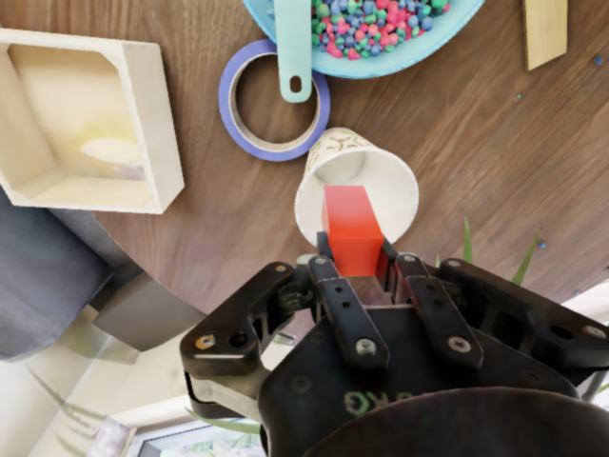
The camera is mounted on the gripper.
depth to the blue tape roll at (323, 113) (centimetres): 24.1
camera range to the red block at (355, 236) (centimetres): 14.4
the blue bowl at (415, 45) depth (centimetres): 18.9
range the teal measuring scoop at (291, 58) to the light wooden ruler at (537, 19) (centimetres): 21.4
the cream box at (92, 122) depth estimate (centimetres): 25.6
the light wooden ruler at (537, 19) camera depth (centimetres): 22.3
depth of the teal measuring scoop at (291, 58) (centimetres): 17.7
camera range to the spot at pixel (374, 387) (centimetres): 6.9
